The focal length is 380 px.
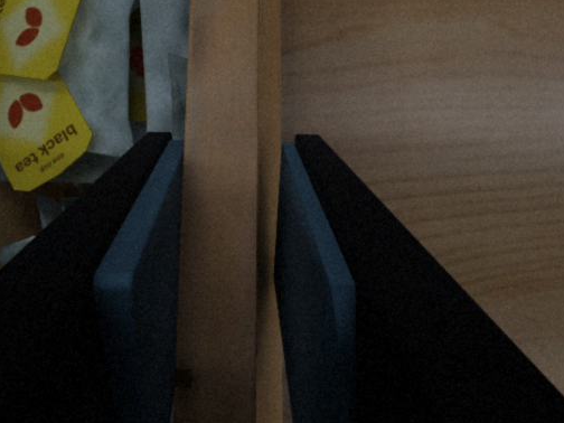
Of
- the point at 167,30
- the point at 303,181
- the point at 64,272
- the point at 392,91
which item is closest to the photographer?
the point at 64,272

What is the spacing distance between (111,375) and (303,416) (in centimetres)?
2.1

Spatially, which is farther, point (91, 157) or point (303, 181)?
point (91, 157)

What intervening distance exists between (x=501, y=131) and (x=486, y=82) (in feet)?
0.060

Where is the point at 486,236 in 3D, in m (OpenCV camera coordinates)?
(0.066, 0.008, 0.132)

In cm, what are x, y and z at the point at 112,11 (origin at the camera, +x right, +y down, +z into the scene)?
(-4.1, -4.9, 8.7)

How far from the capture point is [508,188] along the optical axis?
13.4 centimetres

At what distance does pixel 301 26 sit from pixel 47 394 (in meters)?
0.147

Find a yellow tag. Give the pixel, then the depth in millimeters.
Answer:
(10, 17), 86 millimeters

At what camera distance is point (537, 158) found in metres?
0.134

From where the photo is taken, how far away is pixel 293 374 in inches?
1.97

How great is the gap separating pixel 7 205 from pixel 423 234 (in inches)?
5.13

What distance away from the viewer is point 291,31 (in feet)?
0.467

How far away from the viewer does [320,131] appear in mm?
138

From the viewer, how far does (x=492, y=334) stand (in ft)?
0.085

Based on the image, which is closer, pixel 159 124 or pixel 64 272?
pixel 64 272

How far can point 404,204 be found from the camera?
134 millimetres

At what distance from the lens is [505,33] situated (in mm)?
139
